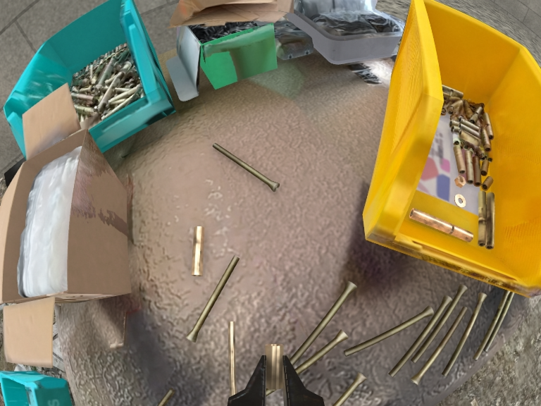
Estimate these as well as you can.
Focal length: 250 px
how much distance between gripper fingers and the anchor bolt near (105, 75)
[1] 335mm [2] 153mm
[1] 335mm
How far must the arm move sideways so the gripper is aligned with the metal sleeve near (470, 165)?
[1] 186mm right [2] 186mm left
[1] 186mm right
Is the grey plastic tub near (329, 48) beyond where the jaws end up after a 70mm advance along their pointing direction?
[1] Yes [2] No
[1] Yes
Operator check: the grey plastic tub near (329, 48) left or right of TCP?
[1] right [2] left
[1] right
Up or down, and how much, to bring the fingers in line with the metal fastener near (394, 371) in the wrist camera picture?
[1] 47mm down [2] 47mm up
[1] 47mm down
